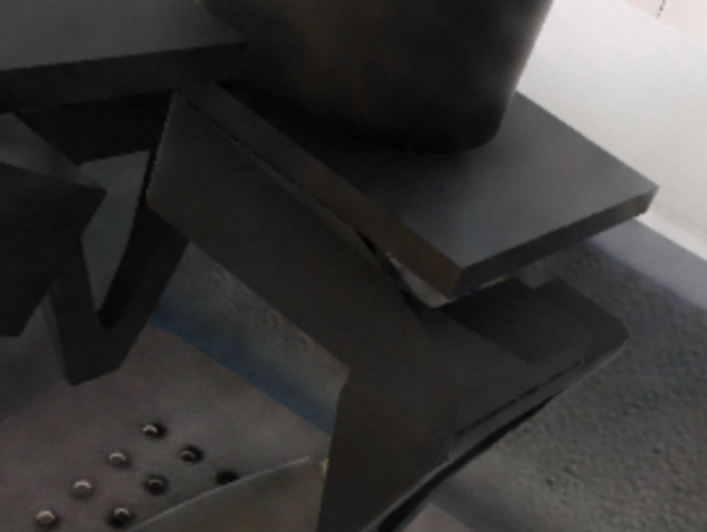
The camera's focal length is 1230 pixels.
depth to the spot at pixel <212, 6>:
8.0 inches
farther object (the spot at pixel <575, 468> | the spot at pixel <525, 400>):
The spot at pixel <575, 468>
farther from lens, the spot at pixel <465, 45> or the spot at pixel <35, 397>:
The spot at pixel <35, 397>
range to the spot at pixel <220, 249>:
8.2 inches
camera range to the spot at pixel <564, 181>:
8.4 inches
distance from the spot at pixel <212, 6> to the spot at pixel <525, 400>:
3.2 inches
